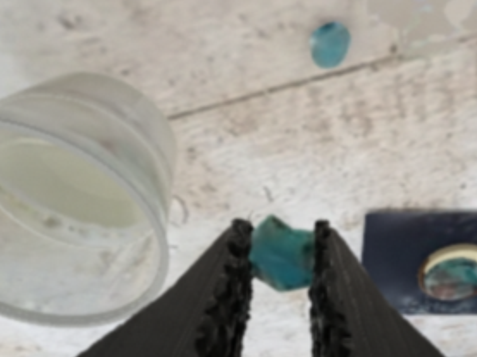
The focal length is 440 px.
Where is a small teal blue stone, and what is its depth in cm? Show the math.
Location: (333, 42)
Endpoints: (330, 22), (330, 68)
Size in pixels = 68 - 22 = 46 px
True size: about 1.7 cm
Distance from the camera = focal length * true size / size in pixels = 440 * 1.7 / 46 = 16.3 cm
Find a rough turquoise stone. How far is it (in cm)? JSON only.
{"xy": [286, 249], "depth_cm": 9.5}
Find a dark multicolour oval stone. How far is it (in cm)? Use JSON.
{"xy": [446, 287], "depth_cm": 22.9}
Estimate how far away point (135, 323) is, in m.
0.06
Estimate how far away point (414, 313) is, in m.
0.26
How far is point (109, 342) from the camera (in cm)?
5.2
